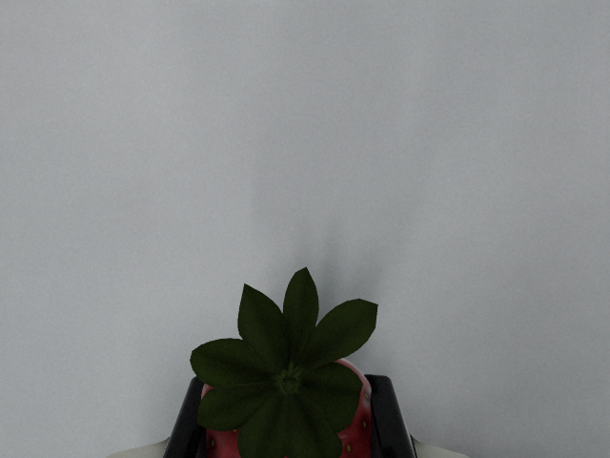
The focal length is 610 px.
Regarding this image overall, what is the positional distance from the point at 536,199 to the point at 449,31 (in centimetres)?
5.9

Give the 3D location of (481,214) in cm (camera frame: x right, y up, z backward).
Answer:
(5.6, 0.5, -19.3)

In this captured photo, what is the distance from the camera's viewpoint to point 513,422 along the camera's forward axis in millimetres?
213

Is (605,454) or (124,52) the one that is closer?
(124,52)

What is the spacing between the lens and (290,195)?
19.0 cm

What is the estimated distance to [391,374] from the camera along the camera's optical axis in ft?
0.679

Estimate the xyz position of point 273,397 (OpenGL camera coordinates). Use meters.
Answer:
(-0.006, -0.033, -0.122)

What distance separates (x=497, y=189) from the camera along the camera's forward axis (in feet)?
0.627

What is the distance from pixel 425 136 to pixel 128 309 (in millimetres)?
109

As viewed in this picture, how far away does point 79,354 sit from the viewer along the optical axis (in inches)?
7.96

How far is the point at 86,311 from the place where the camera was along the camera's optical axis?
0.198 m

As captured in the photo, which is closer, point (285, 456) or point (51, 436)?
point (285, 456)

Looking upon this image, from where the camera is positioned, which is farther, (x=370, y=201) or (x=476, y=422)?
(x=476, y=422)

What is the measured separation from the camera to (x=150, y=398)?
0.207 meters

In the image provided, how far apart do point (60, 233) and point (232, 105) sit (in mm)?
67

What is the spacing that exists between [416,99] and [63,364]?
14.2 cm

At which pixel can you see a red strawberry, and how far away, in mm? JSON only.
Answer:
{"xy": [268, 405], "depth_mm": 122}

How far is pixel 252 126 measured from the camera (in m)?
0.184
